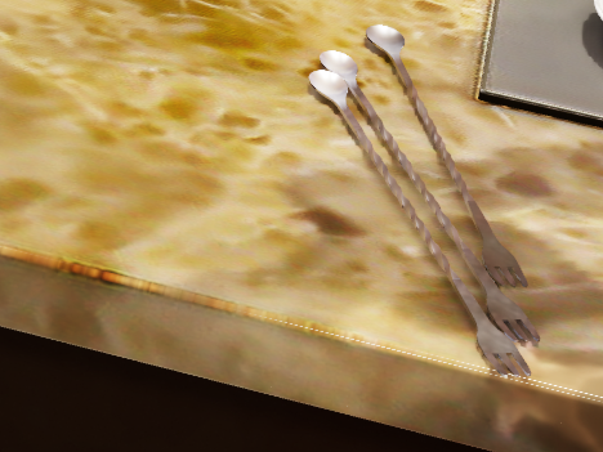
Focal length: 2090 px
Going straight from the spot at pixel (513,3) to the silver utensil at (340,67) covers 15cm.
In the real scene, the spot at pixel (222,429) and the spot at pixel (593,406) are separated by 18cm, point to point.
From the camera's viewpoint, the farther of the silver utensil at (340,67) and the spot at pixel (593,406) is the silver utensil at (340,67).
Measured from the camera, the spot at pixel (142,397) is 94cm away.
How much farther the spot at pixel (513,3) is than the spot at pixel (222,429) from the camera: 23cm.
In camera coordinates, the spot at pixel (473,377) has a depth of 86cm.
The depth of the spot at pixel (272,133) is 100cm.
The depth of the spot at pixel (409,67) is 109cm.
